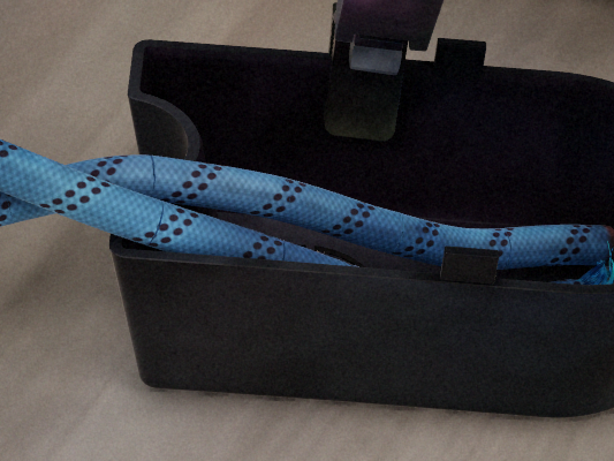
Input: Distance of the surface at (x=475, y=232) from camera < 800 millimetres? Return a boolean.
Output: true
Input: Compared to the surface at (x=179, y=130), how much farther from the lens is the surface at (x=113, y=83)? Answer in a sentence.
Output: The surface at (x=113, y=83) is 101 millimetres farther back.
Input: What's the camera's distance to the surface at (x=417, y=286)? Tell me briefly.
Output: Approximately 616 millimetres.
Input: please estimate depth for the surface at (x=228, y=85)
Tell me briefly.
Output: Roughly 687 millimetres.
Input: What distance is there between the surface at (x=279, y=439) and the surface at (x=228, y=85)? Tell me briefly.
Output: 111 millimetres or so.
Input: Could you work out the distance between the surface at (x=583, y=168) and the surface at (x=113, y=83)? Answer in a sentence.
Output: It comes to 163 millimetres.
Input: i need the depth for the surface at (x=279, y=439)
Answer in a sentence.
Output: It's roughly 647 millimetres from the lens.
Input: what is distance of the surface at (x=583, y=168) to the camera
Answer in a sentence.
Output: I'd estimate 700 millimetres.
